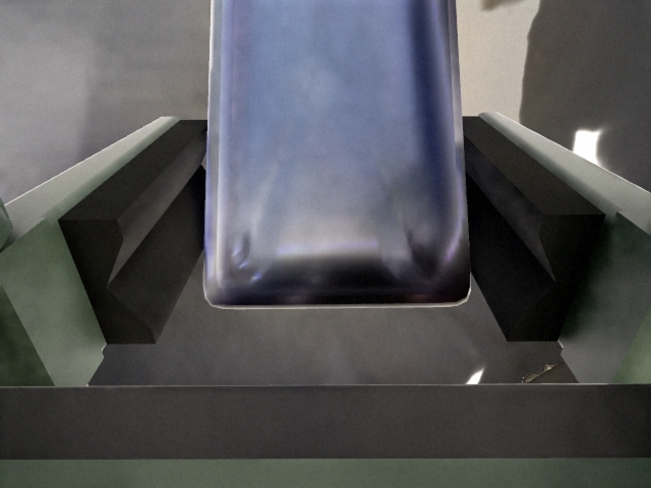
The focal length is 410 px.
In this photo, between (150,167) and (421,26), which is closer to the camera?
(150,167)

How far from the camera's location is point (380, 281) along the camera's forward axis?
8.2cm

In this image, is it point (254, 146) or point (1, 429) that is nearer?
point (1, 429)

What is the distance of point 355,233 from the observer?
0.09 meters

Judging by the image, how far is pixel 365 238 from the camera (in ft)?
0.28

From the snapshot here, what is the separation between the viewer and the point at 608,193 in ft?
0.17

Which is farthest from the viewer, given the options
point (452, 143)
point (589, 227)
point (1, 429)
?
point (452, 143)

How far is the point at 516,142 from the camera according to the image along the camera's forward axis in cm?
7.4

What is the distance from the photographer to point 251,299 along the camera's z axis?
0.08 m

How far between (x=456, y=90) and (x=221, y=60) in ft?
0.16

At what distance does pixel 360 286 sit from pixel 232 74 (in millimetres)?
54

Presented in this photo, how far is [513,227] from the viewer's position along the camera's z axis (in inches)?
2.66

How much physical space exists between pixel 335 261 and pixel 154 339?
3.7cm

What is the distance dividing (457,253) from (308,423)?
5.9cm

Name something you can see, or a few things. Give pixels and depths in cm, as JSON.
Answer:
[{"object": "blue rounded block", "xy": [286, 198], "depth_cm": 8.7}]

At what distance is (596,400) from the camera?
0.085ft

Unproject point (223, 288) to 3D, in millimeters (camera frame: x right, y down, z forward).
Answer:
(-20, 9, 79)

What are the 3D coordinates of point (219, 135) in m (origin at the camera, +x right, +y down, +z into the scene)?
(-0.021, -0.022, 0.082)
